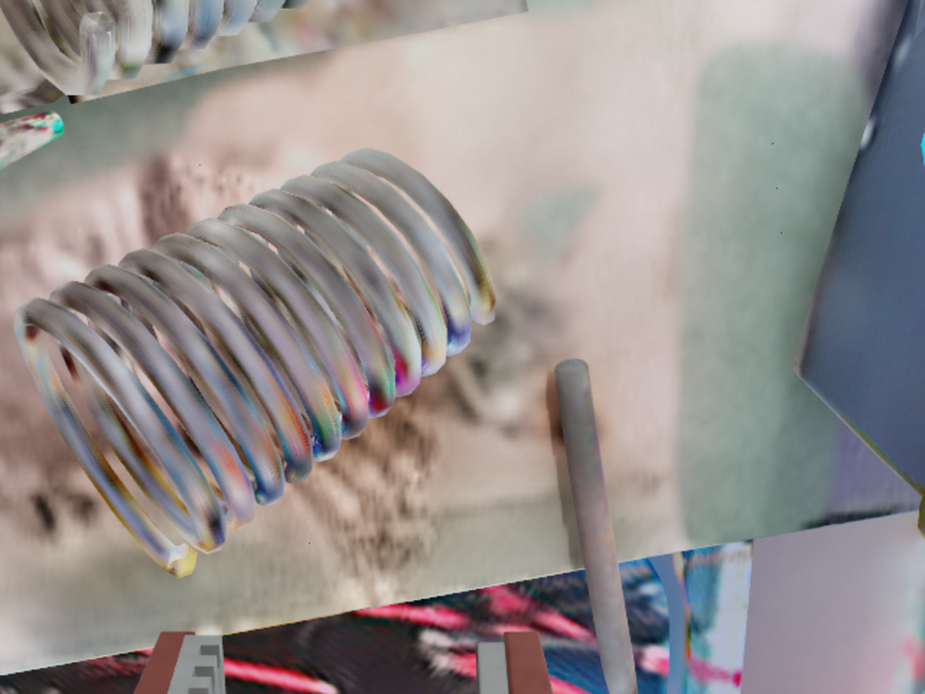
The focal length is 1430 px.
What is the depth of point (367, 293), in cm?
18.7
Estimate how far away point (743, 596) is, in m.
0.510
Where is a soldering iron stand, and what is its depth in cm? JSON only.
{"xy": [264, 321], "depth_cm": 17.9}
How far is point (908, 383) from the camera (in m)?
0.232
